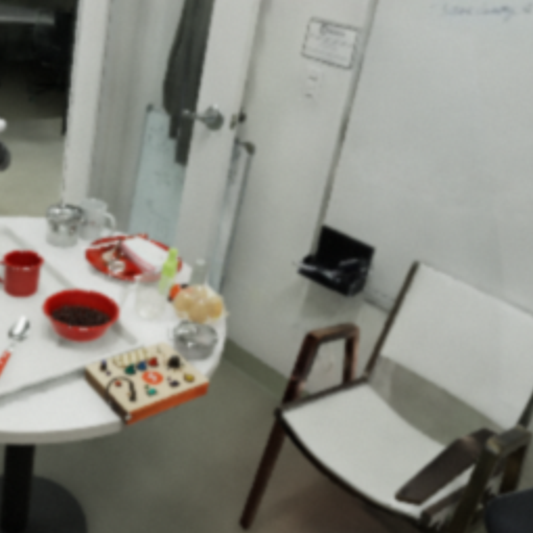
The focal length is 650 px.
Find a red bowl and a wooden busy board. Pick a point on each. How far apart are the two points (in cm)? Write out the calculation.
Red bowl: pixel (76, 295), depth ≈ 144.9 cm
Wooden busy board: pixel (157, 375), depth ≈ 125.8 cm
Gap across the image ≈ 22.4 cm
Depth gap = 144.9 - 125.8 = 19.1 cm
Straight-line distance = √(gap across the image² + depth gap²) = √(22.4² + 19.1²) = 29.4 cm
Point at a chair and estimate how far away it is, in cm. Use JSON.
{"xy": [356, 439], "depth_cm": 173.8}
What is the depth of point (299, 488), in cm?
208.2
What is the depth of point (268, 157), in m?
2.38
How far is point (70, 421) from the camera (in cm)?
114.4
